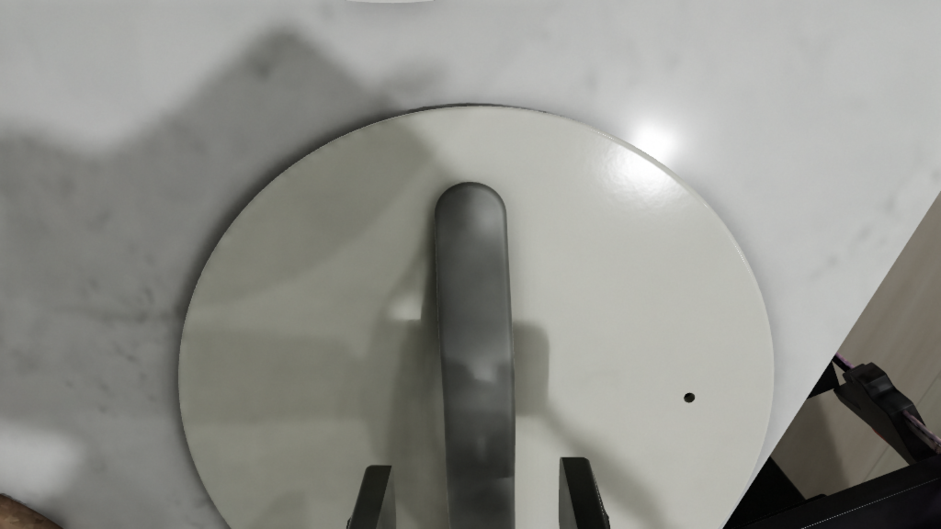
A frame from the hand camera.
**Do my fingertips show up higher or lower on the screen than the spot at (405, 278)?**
Lower.

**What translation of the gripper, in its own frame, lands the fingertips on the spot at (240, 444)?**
0.080 m to the left / 0.016 m down / 0.045 m forward.

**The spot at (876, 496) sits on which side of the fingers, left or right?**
right

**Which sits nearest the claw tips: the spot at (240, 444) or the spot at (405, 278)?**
spot at (405, 278)

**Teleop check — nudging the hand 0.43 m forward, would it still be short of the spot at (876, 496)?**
No.

